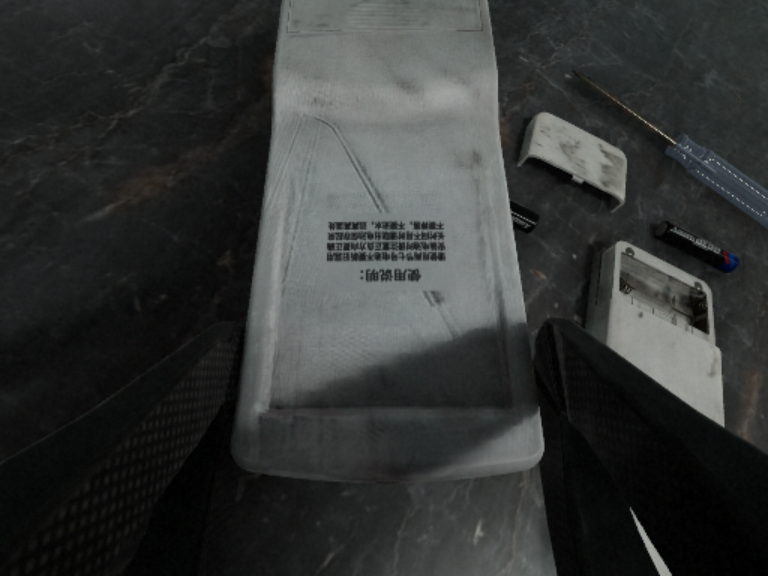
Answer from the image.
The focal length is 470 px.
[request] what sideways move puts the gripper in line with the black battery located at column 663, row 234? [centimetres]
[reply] right 13.7 centimetres
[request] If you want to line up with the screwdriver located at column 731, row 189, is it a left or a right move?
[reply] right
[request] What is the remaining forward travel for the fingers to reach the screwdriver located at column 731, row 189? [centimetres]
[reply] about 17.7 centimetres
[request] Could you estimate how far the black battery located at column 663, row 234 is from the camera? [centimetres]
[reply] about 23.0 centimetres
